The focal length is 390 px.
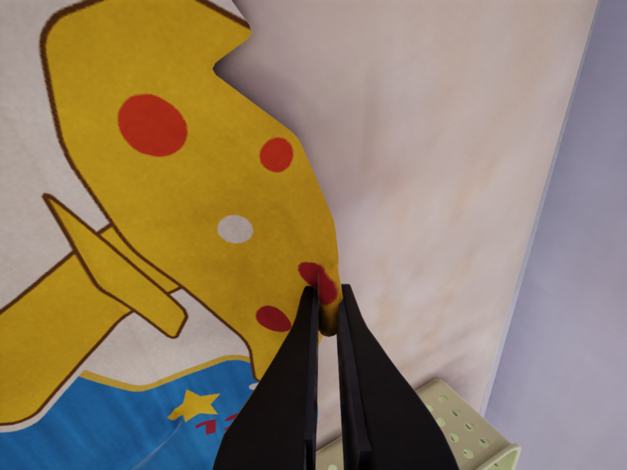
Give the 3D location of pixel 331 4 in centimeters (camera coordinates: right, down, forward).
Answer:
(0.7, -9.2, 15.7)

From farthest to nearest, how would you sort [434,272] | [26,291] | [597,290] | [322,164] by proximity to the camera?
[597,290] > [434,272] > [322,164] > [26,291]

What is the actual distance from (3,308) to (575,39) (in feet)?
1.047

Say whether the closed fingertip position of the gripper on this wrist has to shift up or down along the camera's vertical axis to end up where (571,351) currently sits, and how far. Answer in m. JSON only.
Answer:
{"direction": "down", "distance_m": 0.076}

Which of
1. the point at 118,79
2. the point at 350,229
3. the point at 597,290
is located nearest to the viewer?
the point at 118,79

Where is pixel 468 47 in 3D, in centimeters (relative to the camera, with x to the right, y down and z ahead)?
(7.8, -9.5, 19.7)

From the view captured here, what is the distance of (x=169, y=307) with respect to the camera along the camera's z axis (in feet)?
0.585

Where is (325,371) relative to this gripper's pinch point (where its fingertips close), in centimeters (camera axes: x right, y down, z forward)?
(0.3, 6.2, 10.6)

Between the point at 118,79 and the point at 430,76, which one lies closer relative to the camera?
the point at 118,79

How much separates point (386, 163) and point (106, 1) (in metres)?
0.141

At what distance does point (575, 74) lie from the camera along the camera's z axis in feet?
0.802

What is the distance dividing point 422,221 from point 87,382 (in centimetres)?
20.1

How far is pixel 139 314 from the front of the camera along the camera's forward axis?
17.8 cm

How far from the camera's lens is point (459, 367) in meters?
0.369

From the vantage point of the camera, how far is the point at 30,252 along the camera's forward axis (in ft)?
0.478

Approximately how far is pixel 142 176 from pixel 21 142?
0.123 ft

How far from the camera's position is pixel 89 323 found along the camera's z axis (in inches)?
6.72

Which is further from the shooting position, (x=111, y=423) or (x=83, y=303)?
(x=111, y=423)

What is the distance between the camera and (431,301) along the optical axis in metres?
0.293

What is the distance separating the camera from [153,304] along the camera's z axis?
0.577 feet

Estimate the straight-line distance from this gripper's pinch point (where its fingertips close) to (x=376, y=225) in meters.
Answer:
0.078

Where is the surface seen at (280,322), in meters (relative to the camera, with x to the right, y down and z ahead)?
(-0.016, 0.041, 0.184)

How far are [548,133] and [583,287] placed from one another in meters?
0.151

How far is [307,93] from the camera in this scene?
0.558 feet

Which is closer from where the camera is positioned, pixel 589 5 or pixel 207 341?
pixel 207 341

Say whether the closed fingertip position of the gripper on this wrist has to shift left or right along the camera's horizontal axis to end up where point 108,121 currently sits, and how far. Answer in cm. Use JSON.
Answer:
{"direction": "left", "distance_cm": 7.3}

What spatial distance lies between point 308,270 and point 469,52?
141 mm
